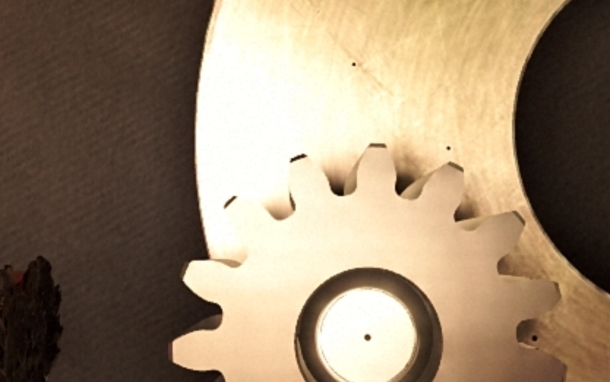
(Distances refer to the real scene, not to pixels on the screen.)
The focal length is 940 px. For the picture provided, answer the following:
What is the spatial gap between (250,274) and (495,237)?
26 mm

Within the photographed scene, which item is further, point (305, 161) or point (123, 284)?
point (123, 284)

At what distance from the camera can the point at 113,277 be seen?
13.3 centimetres

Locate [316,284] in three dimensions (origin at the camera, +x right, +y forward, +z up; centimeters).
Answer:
(0.1, 10.0, -1.0)

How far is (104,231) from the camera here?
0.133 metres

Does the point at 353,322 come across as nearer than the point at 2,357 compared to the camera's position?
No

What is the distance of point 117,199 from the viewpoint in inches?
5.26

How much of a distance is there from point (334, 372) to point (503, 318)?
19 mm

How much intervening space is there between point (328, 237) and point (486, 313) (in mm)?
19

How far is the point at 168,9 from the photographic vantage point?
0.136 m

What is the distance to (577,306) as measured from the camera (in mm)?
126

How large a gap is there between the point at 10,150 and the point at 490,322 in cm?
7.3

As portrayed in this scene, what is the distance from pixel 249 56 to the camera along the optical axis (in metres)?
0.127

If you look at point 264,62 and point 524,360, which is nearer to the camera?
point 524,360

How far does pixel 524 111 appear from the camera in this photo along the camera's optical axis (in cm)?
13.5

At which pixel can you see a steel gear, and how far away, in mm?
(262,349), 99 mm

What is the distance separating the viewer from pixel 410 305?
0.100m

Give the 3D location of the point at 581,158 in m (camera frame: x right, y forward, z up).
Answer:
(0.040, 0.135, 0.005)
